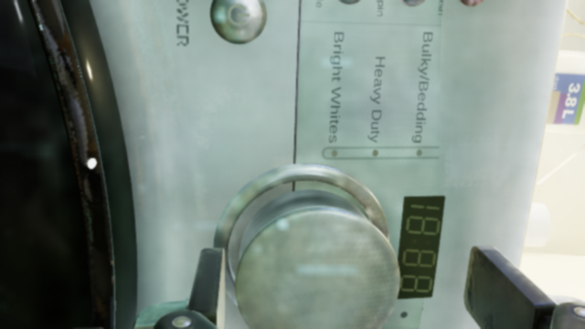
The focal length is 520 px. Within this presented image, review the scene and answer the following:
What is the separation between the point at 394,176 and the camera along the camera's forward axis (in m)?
0.176

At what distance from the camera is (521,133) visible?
17.7 cm

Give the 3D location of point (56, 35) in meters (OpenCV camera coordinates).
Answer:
(-0.064, -0.035, 0.140)

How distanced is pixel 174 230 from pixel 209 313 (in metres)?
0.059

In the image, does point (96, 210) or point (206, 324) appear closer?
point (206, 324)

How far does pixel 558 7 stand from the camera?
16.7cm

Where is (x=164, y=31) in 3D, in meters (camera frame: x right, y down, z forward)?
(-0.038, -0.040, 0.155)

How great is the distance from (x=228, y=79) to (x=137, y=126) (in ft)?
0.106

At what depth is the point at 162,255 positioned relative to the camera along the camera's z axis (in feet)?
0.575

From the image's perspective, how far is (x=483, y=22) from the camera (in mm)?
165

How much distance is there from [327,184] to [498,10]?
7.8 cm

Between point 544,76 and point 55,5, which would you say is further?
point 544,76

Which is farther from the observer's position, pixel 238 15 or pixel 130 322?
pixel 130 322

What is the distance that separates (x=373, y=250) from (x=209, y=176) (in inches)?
2.25

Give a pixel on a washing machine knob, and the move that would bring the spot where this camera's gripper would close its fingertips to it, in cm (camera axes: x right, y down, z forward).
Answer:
(299, 259), offset (-1.4, -0.4, -1.7)

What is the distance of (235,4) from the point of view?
15.4 centimetres

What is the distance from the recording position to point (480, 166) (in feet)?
0.587

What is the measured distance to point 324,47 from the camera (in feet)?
0.529
